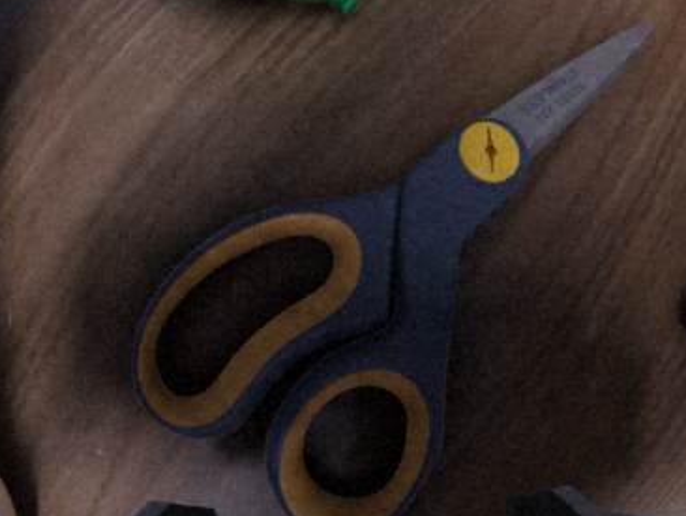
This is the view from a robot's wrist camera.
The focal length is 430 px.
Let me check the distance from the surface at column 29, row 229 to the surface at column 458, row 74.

~14.2 cm

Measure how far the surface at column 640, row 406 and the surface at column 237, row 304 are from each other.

Straight line: 12.6 cm.

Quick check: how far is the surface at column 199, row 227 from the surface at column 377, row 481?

Around 8.5 cm, point to point.

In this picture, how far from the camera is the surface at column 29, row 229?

About 11.2 cm from the camera.

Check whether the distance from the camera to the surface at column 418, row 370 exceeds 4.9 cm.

Yes

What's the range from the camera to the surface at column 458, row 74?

Looks like 11.5 cm.

